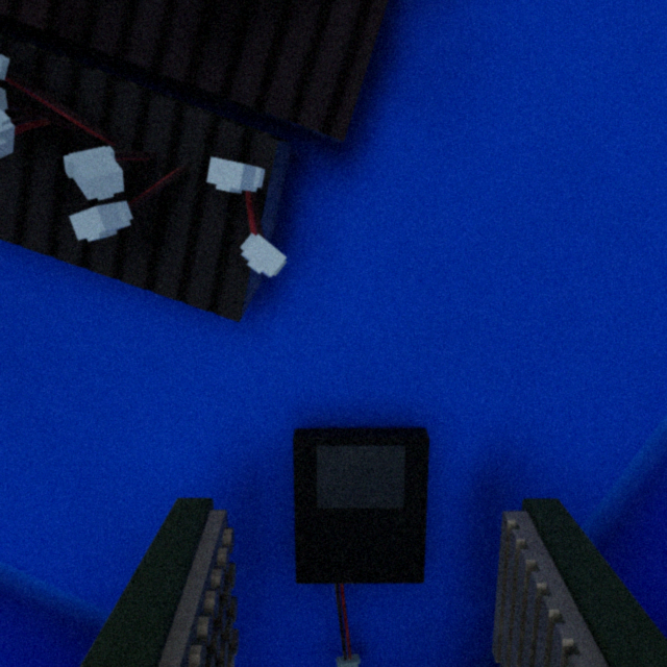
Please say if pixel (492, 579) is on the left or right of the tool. Right.
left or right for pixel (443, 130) Right.
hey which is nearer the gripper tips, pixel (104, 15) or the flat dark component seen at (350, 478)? The flat dark component seen at (350, 478).
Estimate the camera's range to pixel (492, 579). About 5 inches.
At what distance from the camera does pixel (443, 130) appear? About 4 inches.
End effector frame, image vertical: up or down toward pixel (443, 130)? Up.
